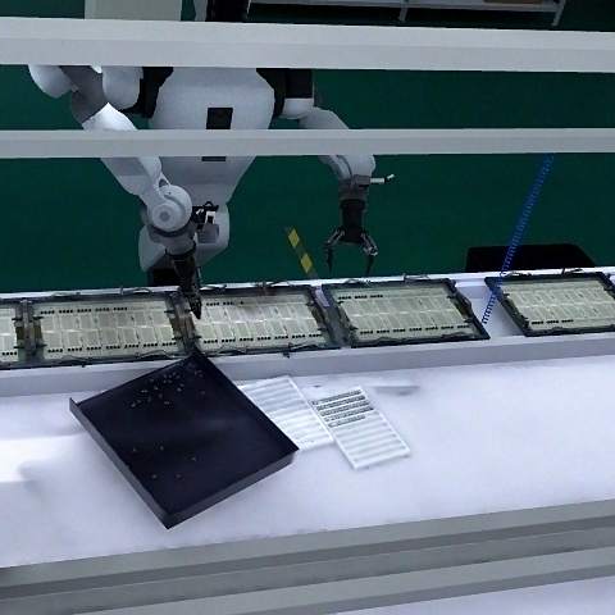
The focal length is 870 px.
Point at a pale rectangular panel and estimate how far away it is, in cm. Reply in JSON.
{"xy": [245, 338], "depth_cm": 207.1}
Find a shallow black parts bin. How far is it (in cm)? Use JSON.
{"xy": [224, 428], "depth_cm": 182.9}
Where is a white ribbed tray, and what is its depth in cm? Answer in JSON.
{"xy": [363, 432], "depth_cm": 194.9}
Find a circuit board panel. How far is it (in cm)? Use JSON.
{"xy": [414, 328], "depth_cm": 216.7}
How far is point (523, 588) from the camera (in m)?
1.673
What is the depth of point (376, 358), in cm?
209.2
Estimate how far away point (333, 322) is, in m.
2.248
